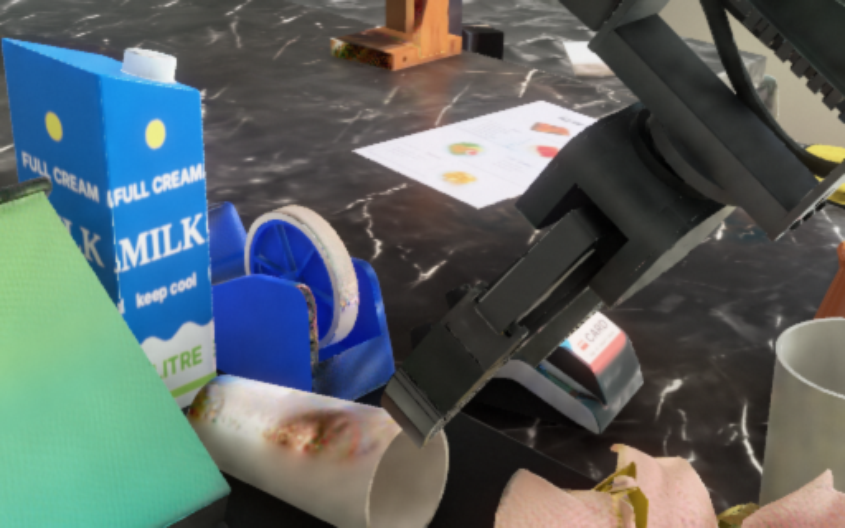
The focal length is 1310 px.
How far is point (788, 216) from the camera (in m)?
0.45
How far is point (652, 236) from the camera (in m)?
0.47
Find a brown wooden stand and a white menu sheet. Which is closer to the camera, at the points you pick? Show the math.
Brown wooden stand: at (406, 33), depth ≈ 179.7 cm
White menu sheet: at (448, 164), depth ≈ 140.3 cm
Comparison: 140.3 < 179.7
Answer: white menu sheet
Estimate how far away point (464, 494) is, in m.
0.68
